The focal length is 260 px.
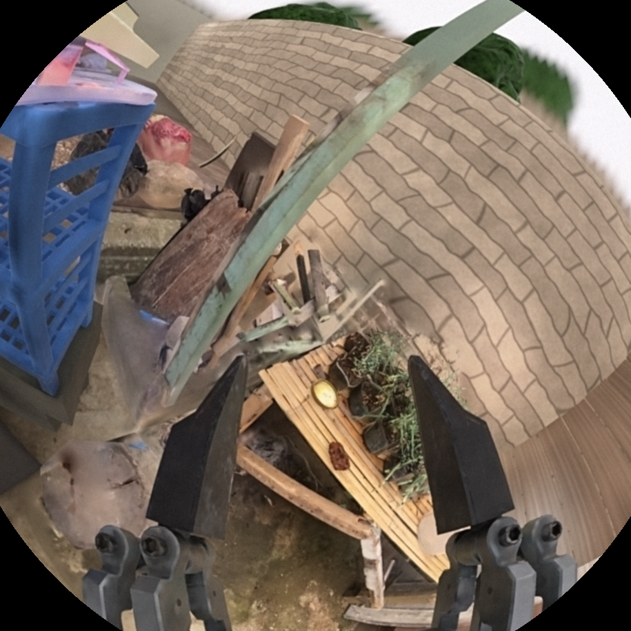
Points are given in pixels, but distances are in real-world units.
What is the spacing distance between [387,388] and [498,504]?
67.9cm

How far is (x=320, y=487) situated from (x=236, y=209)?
35.54 inches

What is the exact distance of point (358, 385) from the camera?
0.601 meters

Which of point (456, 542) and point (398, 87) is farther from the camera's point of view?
point (398, 87)

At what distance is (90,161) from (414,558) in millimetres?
882

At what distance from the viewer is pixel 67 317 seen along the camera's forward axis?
0.769 ft

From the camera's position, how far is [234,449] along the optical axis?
2.63 inches

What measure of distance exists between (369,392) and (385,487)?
0.847 ft

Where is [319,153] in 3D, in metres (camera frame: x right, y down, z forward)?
(0.004, -0.188, 0.255)

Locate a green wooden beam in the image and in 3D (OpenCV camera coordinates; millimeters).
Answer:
[257, 237], at (-72, -96, 301)

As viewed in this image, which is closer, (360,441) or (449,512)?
(449,512)

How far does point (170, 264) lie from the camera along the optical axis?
22.81 inches

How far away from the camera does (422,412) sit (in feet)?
0.233

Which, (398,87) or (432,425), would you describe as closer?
(432,425)

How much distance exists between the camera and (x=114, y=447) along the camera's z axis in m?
0.373

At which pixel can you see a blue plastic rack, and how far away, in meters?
(47, 263), 0.134 meters

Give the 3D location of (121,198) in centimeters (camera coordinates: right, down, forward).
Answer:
(-49.2, -29.8, 46.8)

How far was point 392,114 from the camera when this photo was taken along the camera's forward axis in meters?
0.229

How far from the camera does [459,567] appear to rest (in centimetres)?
3.4
